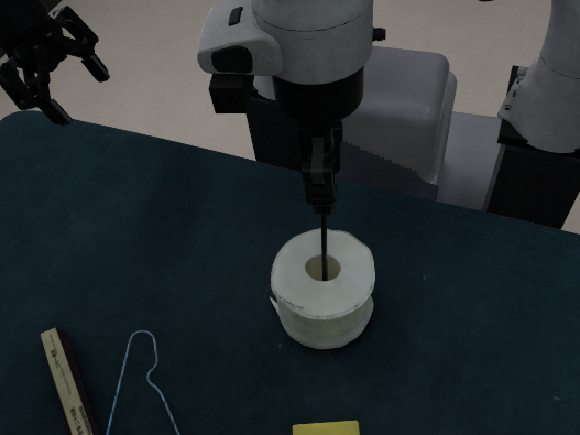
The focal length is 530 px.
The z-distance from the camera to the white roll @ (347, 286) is 64.6 cm.
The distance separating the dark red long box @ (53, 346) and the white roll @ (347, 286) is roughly 39.5 cm.
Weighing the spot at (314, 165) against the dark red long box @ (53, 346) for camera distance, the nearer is the spot at (314, 165).
